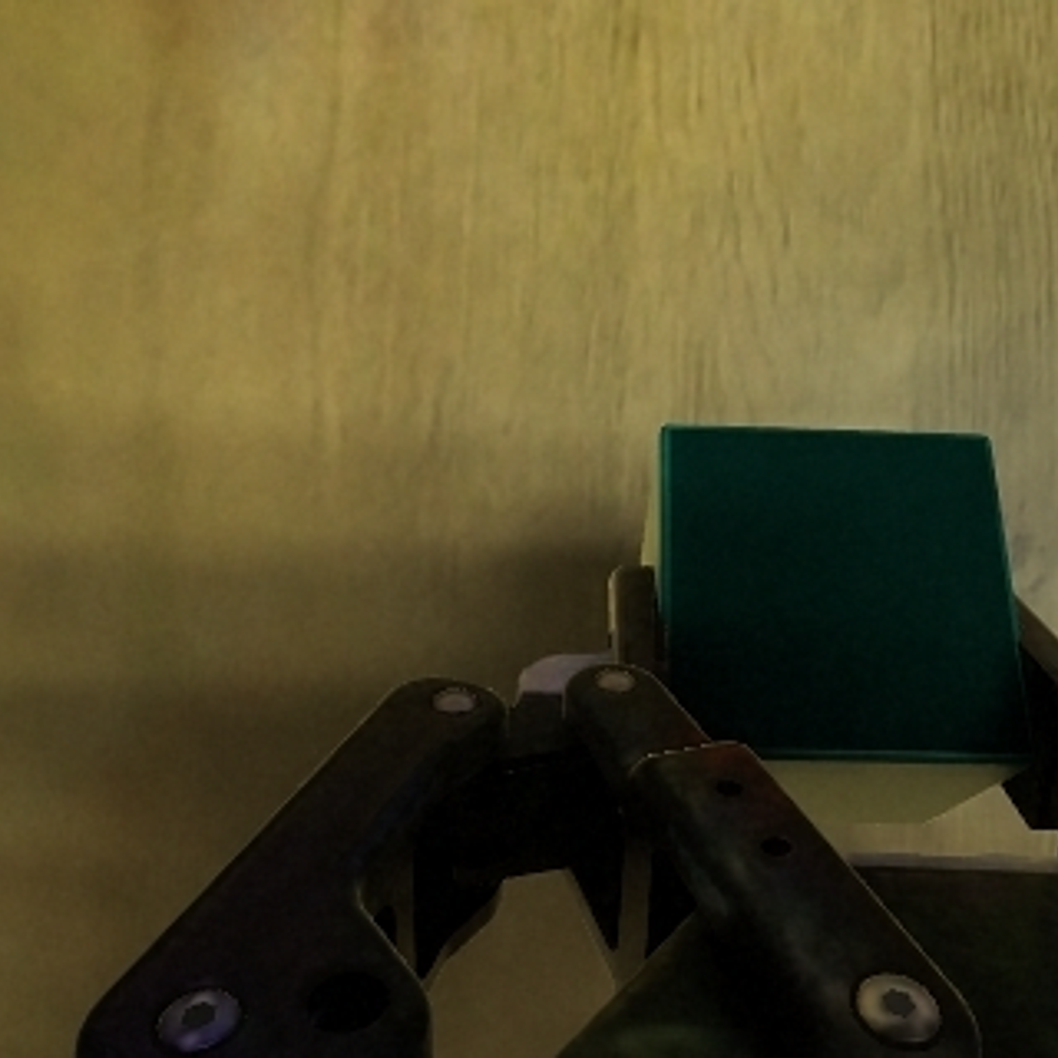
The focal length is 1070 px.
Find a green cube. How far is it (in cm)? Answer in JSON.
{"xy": [818, 550], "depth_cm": 15.2}
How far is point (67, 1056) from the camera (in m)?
0.24
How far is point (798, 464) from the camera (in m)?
0.16
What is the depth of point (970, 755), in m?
0.14
